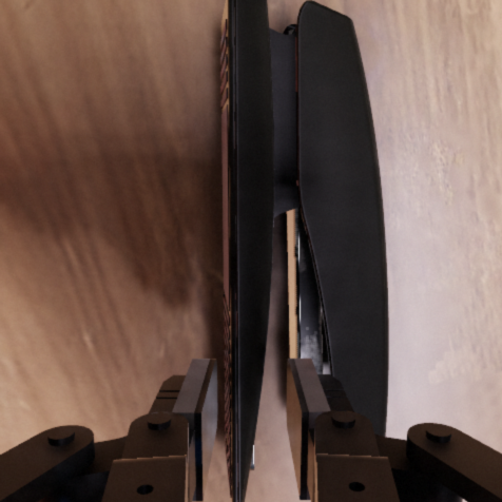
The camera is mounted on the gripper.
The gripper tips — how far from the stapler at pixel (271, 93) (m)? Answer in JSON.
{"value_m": 0.085}
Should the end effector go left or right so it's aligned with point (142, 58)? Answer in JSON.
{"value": "left"}
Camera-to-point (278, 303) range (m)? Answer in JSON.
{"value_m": 0.193}
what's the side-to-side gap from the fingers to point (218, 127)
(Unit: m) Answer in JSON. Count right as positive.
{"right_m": -0.011}
